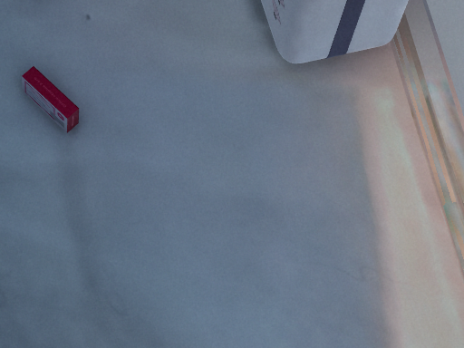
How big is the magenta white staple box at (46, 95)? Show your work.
Physical size ≈ 7.5 cm
Opposite edges: (23, 74), (76, 124)
Size in the image = √((76 - 23)² + (124 - 74)²) = 73 px
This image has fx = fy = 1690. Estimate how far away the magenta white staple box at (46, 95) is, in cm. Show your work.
Depth = focal length · physical size / size in the image = 1690 · 7.5 / 73 = 173.6 cm
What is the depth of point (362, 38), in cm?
173.2
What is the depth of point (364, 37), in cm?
173.2
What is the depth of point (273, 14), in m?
1.748
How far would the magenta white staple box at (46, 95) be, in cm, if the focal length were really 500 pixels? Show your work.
Depth = focal length · physical size / size in the image = 500 · 7.5 / 73 = 51.4 cm
